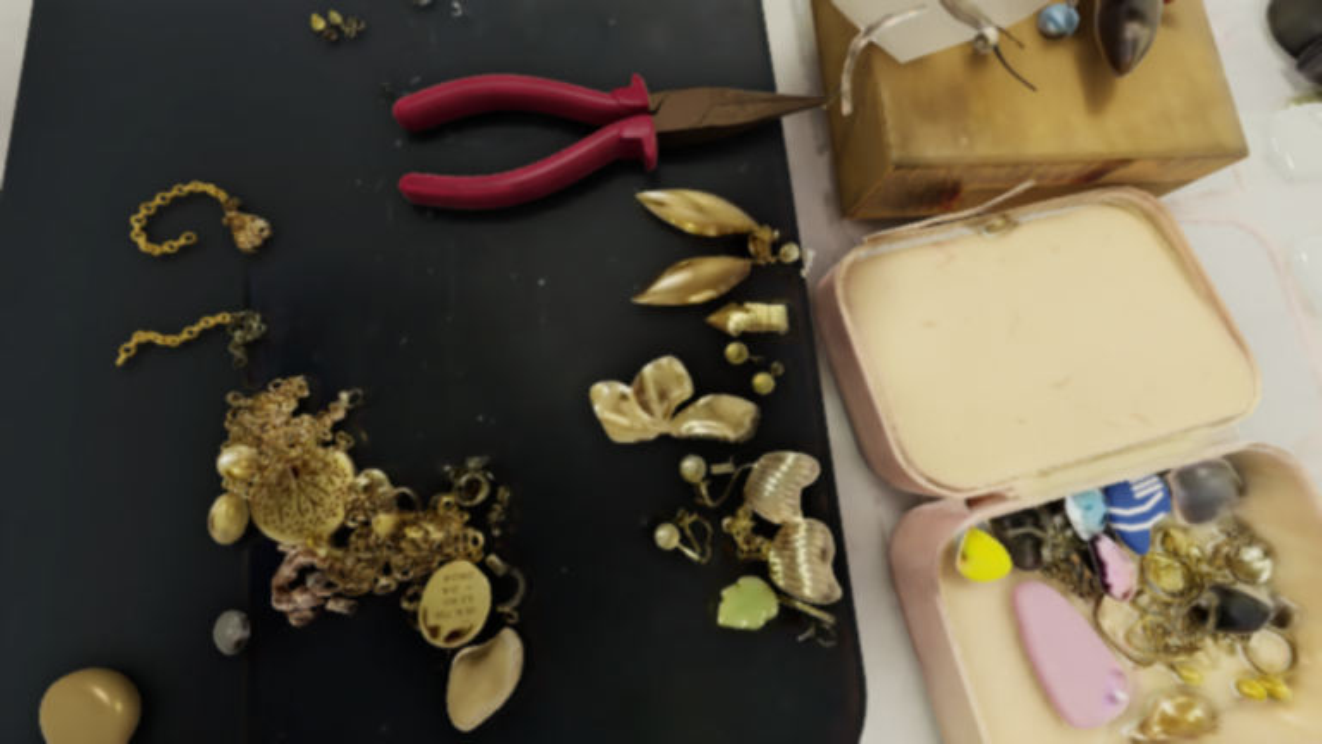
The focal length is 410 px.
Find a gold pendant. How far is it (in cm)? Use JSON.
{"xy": [481, 682], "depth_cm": 12.4}
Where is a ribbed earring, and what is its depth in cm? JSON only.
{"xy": [813, 579], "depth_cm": 13.0}
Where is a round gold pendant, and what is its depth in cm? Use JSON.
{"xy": [290, 491], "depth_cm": 13.4}
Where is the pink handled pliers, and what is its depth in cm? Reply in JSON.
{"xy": [629, 133], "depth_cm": 14.9}
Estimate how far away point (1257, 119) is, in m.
0.222
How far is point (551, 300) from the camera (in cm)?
15.2
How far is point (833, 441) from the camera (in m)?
0.182
